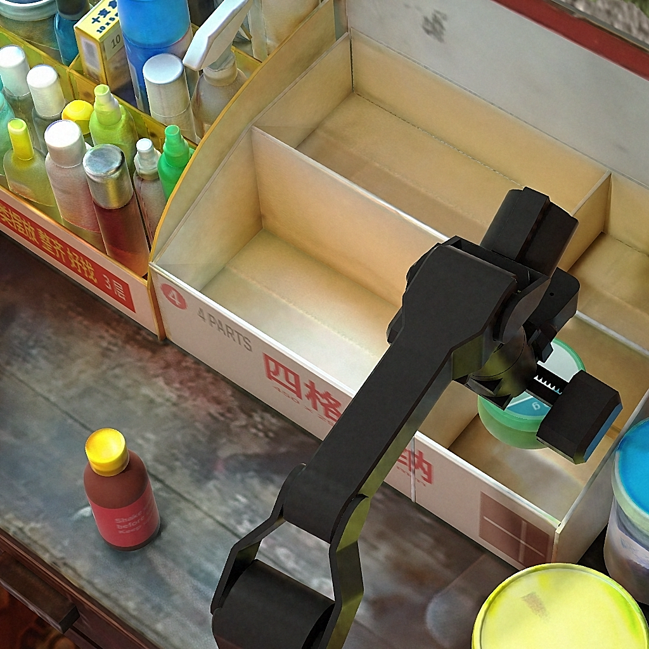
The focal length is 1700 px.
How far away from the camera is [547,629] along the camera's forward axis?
1.35 meters

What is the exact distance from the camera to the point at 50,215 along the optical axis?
1.70 metres

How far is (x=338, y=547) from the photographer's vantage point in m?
1.06

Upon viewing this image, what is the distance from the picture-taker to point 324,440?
1.08 m

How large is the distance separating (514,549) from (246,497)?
0.833 feet

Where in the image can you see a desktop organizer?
[301, 46]

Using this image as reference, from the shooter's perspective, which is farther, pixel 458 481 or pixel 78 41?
pixel 78 41

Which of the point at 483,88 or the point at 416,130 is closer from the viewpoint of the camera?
the point at 483,88

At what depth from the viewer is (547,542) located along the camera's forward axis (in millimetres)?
1433

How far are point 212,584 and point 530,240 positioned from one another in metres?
0.49

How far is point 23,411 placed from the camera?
5.361ft

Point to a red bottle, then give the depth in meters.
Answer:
(139, 522), 1.505 meters

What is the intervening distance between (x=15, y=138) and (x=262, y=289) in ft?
0.91

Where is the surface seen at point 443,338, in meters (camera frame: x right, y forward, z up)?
(0.078, 1.119, -0.009)

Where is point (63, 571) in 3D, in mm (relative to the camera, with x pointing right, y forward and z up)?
(-236, 1535, -223)

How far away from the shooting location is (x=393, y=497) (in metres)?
1.56

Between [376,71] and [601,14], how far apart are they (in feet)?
1.15

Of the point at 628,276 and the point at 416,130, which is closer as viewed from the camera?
the point at 628,276

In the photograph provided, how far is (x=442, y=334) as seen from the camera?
112.0 centimetres
